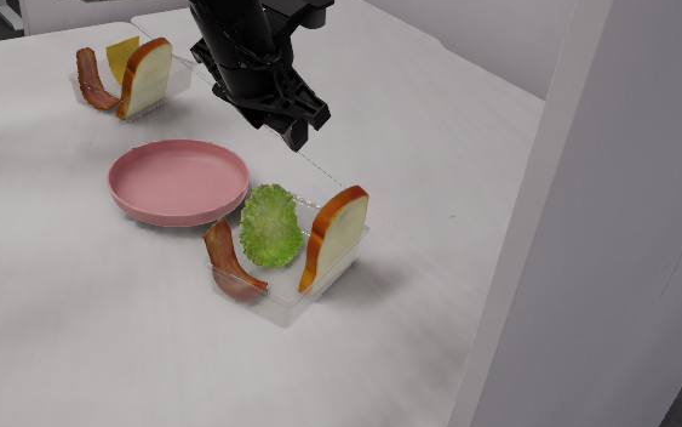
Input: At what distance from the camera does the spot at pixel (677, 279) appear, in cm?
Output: 95.1 centimetres
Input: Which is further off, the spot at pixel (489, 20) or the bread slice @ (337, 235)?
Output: The spot at pixel (489, 20)
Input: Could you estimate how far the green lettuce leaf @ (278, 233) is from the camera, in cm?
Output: 97.0 centimetres
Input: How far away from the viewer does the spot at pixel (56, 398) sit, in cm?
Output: 74.2 centimetres
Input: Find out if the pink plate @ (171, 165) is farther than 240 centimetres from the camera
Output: No
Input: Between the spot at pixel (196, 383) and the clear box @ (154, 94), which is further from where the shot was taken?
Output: The clear box @ (154, 94)
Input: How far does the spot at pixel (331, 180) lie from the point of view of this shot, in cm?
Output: 113.4 centimetres
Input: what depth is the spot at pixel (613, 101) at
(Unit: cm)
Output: 52.3 centimetres
